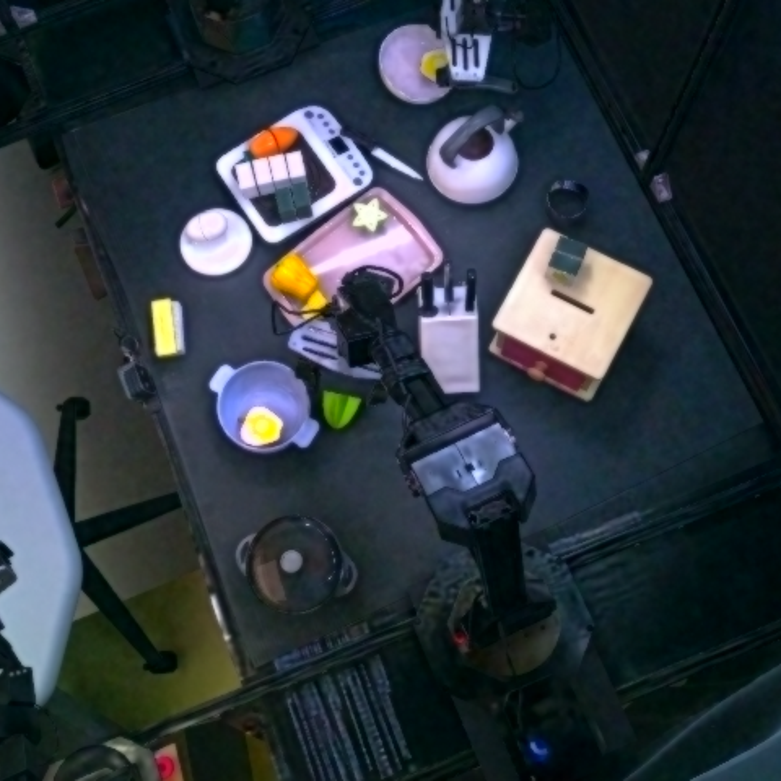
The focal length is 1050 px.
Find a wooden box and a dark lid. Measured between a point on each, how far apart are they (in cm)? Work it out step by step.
Wooden box: pixel (599, 306), depth ≈ 129.6 cm
Dark lid: pixel (275, 570), depth ≈ 127.5 cm
Difference across the image ≈ 51.1 cm
Depth difference = 129.6 - 127.5 = 2.1 cm
Distance = √(difference across the image² + depth difference²) = √(51.1² + 2.1²) = 51.1 cm
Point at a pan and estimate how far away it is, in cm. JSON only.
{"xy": [404, 83], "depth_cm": 150.0}
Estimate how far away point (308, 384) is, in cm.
134.0
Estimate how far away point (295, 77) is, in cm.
153.0
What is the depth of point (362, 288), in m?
1.16
